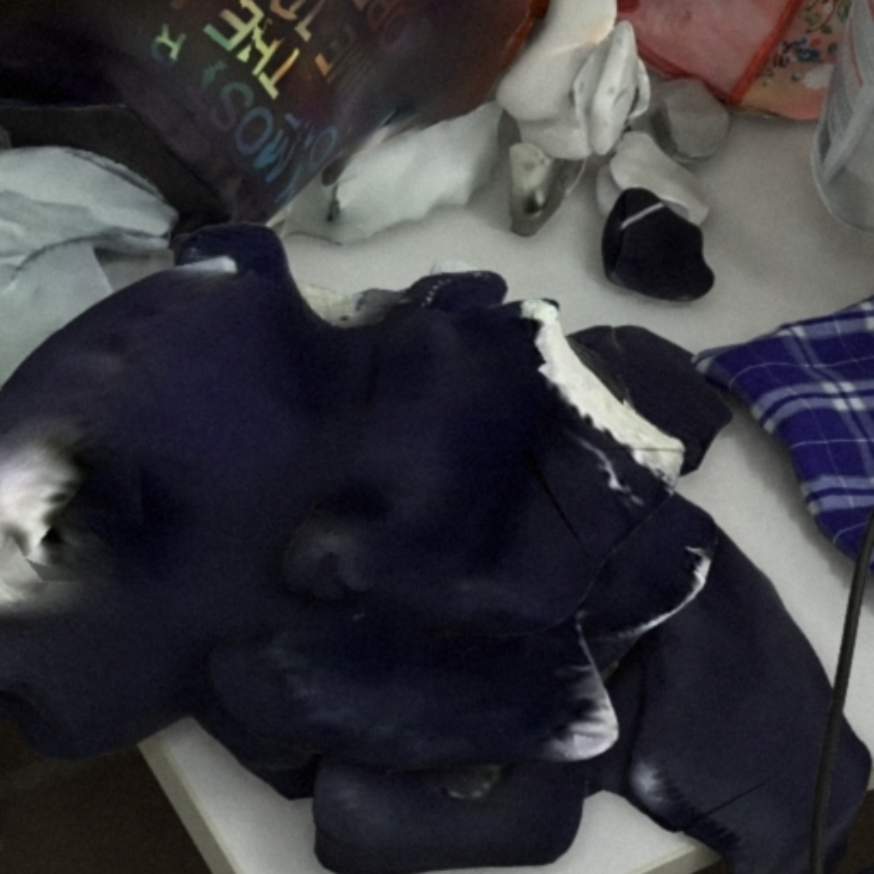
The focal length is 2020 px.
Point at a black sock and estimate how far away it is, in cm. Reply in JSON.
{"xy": [670, 264], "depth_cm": 135.2}
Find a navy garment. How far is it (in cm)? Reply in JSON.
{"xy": [261, 440], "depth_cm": 106.8}
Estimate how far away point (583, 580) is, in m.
1.031
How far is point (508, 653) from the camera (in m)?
1.034
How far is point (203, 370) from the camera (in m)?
1.055
